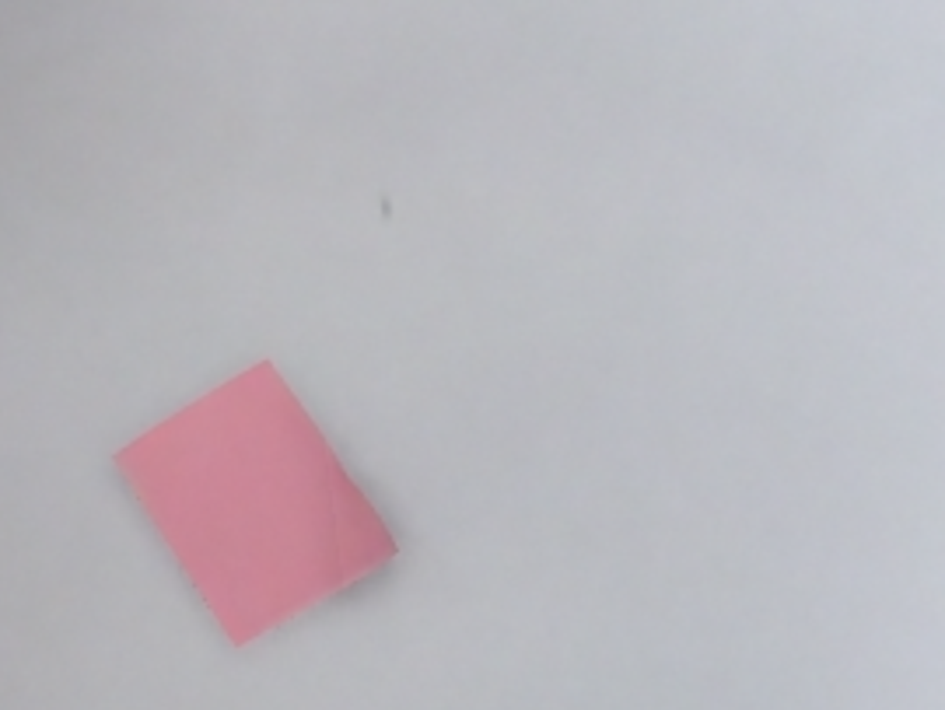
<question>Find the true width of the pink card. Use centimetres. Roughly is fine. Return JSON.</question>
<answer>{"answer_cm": 5}</answer>
